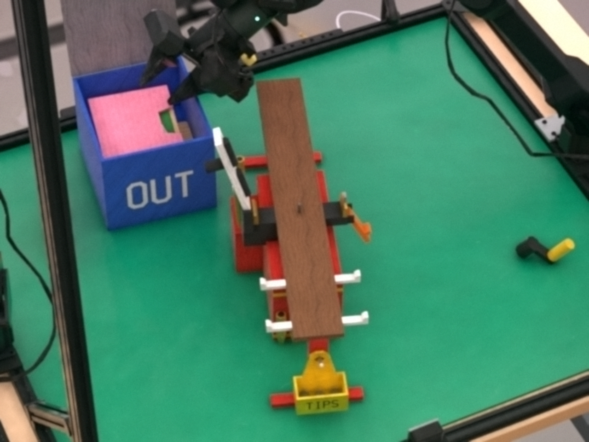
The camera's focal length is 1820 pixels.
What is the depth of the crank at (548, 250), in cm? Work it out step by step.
True size ≈ 7.4 cm
Edge pixels: (515, 248), (567, 252)
Size in the image = √((567 − 515)² + (252 − 248)²) = 52 px
Depth = focal length × true size ÷ size in the image = 1820 × 7.4 ÷ 52 = 259.0 cm
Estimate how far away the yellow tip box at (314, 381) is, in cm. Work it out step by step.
True size ≈ 6.7 cm
Edge pixels: (293, 384), (345, 379)
Size in the image = √((345 − 293)² + (384 − 379)²) = 52 px
Depth = focal length × true size ÷ size in the image = 1820 × 6.7 ÷ 52 = 234.5 cm
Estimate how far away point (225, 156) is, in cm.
229.8
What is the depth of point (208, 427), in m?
2.344
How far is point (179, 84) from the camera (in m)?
2.653
